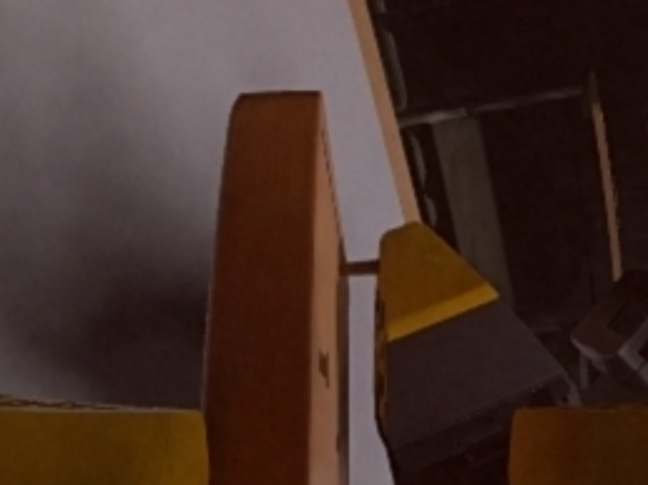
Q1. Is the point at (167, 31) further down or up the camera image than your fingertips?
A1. The point at (167, 31) is further up in the camera image.

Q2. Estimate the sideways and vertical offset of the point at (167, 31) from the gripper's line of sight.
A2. 8.9 cm left and 11.1 cm up in the gripper's frame.

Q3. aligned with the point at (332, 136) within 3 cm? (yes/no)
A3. No

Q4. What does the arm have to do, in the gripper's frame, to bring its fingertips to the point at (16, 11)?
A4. Should be 11.9 cm left, 10.5 cm up and 7.6 cm forward.

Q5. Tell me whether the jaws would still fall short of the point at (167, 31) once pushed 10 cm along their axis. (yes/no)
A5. Yes

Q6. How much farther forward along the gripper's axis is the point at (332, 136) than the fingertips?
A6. 28.4 cm along the approach axis.

